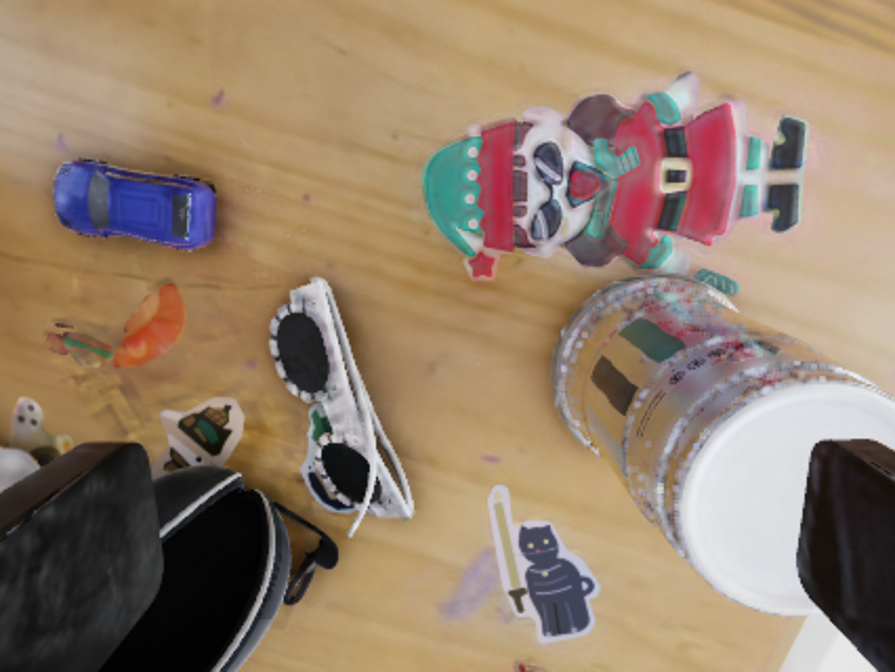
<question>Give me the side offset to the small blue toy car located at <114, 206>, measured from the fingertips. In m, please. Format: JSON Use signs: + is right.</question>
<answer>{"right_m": -0.147}</answer>
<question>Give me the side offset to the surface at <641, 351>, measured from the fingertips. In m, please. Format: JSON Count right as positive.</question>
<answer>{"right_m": 0.060}</answer>
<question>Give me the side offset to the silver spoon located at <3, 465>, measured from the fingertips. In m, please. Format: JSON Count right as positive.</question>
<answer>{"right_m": -0.237}</answer>
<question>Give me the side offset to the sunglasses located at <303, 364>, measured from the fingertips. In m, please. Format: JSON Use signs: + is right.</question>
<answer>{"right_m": -0.073}</answer>
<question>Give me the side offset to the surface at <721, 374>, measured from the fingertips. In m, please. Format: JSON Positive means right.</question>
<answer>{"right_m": 0.068}</answer>
